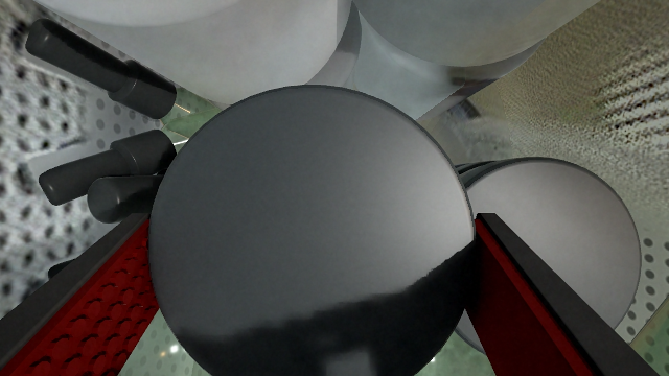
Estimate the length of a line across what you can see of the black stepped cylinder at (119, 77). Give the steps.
Real size ~ 2.0 cm
Edge pixels: (109, 97), (130, 59)
Size in pixels = sqrt((130 - 109)**2 + (97 - 59)**2) = 43 px
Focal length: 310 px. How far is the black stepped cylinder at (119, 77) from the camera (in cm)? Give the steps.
Depth = focal length * real size / size in pixels = 310 * 2.0 / 43 = 14.4 cm
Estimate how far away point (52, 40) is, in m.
0.11
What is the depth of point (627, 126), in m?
0.16
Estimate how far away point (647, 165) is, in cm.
15.7
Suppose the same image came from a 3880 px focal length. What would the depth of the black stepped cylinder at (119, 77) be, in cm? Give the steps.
Depth = focal length * real size / size in pixels = 3880 * 2.0 / 43 = 180.5 cm
